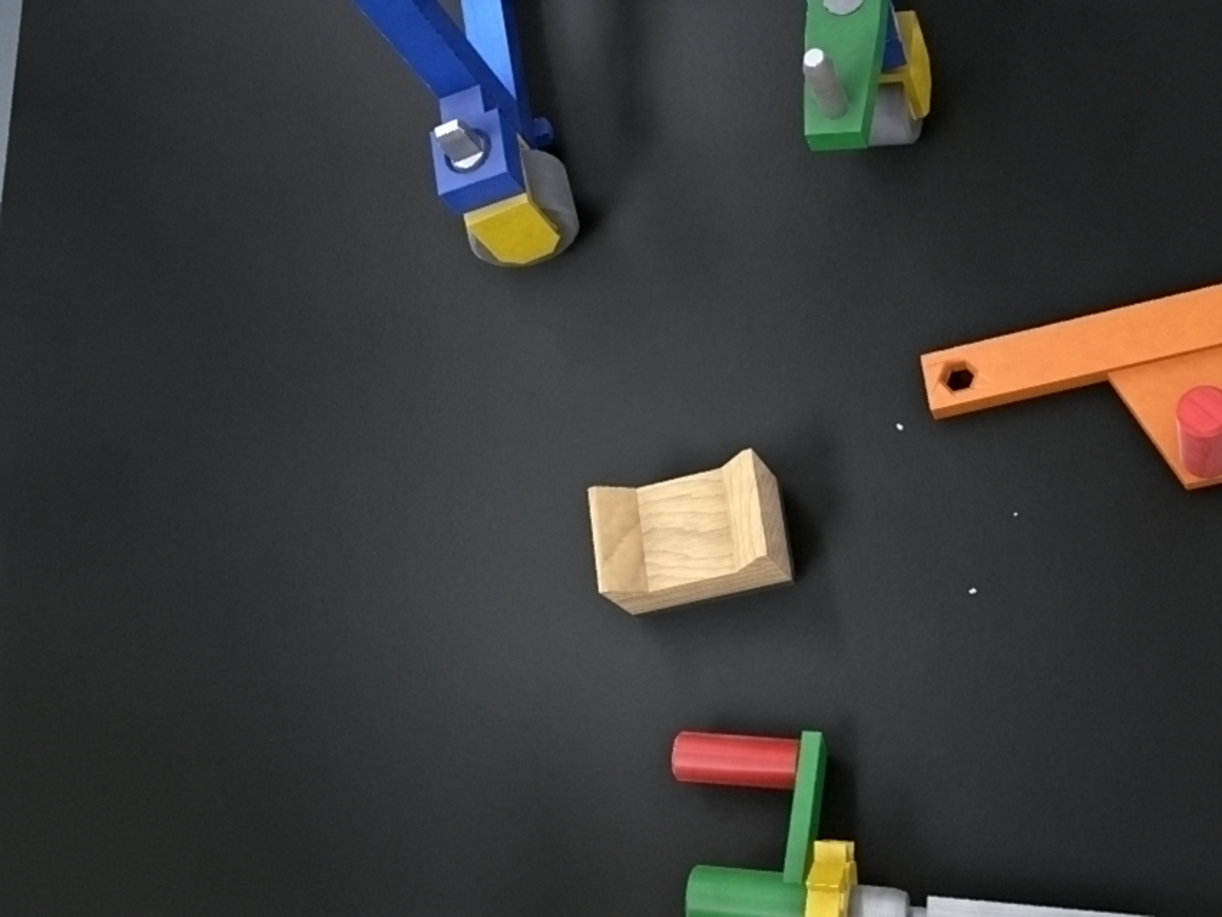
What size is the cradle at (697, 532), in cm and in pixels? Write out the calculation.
Actual span ≈ 6.4 cm
Edges: (596, 555), (784, 513)
Apparent span = √((784 - 596)² + (555 - 513)²) = 193 px
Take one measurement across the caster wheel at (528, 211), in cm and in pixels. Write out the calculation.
Actual span ≈ 4.5 cm
Edges: (494, 264), (561, 163)
Apparent span = √((561 - 494)² + (264 - 163)²) = 121 px
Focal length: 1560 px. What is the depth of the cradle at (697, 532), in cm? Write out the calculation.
Distance from the camera = focal length × actual span / apparent span = 1560 × 6.4 / 193 = 51.7 cm
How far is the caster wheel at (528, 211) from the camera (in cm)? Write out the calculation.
Distance from the camera = focal length × actual span / apparent span = 1560 × 4.5 / 121 = 58.0 cm
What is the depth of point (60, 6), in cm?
70.8
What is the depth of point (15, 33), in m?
1.811
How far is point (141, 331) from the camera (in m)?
0.632
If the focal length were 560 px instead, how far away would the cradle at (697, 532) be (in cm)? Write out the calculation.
Distance from the camera = focal length × actual span / apparent span = 560 × 6.4 / 193 = 18.6 cm
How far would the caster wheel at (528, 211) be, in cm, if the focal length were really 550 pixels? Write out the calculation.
Distance from the camera = focal length × actual span / apparent span = 550 × 4.5 / 121 = 20.5 cm
